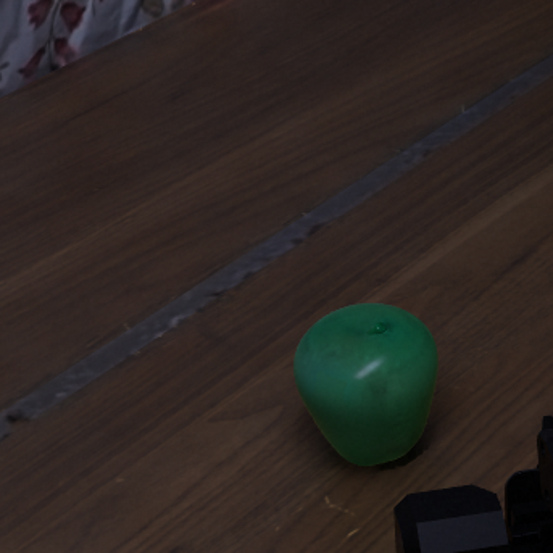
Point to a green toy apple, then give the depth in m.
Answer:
[379, 403], 0.825 m

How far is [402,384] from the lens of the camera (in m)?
0.82

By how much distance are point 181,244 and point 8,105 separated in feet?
0.70

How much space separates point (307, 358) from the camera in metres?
0.84

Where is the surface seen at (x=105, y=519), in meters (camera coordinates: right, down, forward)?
(-0.081, 0.116, 0.852)

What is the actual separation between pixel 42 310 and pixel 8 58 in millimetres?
264

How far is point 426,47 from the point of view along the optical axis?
4.005 feet

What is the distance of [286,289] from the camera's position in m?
1.00

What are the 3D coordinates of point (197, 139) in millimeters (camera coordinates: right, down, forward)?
(-51, -88, 1137)

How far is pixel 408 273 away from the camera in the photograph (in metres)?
1.00

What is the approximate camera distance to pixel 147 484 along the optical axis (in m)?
0.87

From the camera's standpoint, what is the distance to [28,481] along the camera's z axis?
2.882 ft

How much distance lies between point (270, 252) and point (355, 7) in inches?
12.42

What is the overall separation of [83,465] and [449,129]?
369 mm

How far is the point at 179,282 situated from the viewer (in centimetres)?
100.8
